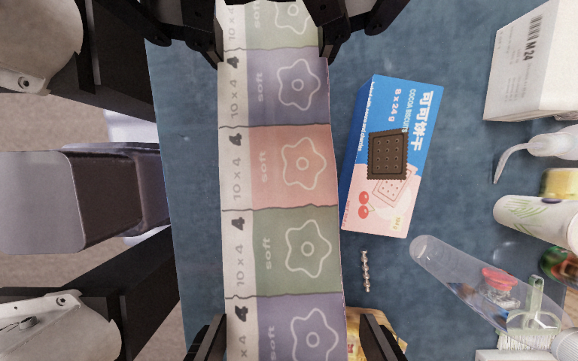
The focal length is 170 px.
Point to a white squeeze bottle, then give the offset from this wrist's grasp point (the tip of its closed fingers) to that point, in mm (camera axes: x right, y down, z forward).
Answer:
(555,142), offset (369, -146, 120)

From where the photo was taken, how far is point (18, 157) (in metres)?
0.260

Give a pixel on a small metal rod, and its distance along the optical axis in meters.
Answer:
[364,258], 0.287 meters

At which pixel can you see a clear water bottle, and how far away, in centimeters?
(497, 295), 16.9 centimeters

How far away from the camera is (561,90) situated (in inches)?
8.09

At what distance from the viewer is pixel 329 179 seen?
4.30 inches

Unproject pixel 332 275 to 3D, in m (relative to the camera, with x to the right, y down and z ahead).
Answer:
(0.028, 0.061, 0.108)

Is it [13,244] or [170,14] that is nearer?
[170,14]

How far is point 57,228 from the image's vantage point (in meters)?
0.275

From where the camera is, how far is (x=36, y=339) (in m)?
0.232

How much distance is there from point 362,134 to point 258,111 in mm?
161

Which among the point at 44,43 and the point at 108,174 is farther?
the point at 108,174

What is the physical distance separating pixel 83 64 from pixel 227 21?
29.5 cm

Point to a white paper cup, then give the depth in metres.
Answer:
[546,218], 0.224 metres

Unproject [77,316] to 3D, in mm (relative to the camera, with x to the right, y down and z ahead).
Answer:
(-339, 217, 270)

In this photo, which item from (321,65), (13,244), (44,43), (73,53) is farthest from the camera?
(13,244)

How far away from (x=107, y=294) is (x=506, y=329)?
53.6cm

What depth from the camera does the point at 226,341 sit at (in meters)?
0.106

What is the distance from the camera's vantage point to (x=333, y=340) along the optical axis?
0.344 ft

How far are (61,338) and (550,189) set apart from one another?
78.2 cm

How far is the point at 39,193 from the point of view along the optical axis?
0.268 metres
